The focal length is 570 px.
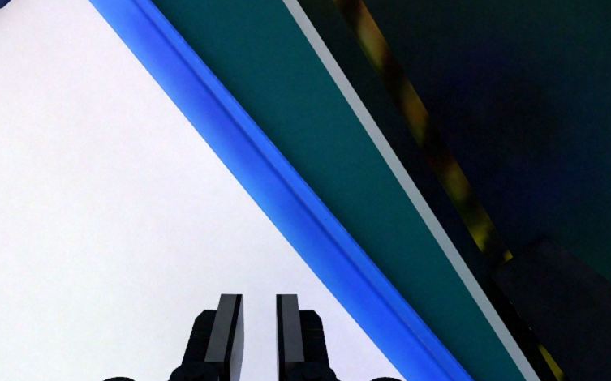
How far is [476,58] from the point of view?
1144 millimetres

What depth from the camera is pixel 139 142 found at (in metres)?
0.393

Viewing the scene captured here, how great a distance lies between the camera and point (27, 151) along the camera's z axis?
40.1 cm

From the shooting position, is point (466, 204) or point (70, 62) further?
point (466, 204)

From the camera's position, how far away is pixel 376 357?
39.9 cm

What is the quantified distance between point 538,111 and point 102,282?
0.987 m

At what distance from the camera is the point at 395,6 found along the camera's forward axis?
44.74 inches

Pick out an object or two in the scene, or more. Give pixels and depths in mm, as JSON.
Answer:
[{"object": "large blue bin", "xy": [279, 199], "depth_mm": 304}]

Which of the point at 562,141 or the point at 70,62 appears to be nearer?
the point at 70,62

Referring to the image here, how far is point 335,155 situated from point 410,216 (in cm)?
6.6

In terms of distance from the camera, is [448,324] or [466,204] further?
[466,204]

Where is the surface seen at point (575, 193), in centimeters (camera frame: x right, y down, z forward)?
(54.3, 0.5, 117.6)

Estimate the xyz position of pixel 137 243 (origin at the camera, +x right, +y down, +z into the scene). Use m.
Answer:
(-0.119, 0.038, 0.403)

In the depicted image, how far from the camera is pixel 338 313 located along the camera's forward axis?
397 millimetres

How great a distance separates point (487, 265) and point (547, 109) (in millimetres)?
339

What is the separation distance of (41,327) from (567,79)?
41.73 inches

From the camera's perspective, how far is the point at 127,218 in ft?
1.316

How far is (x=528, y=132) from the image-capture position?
1.162 m
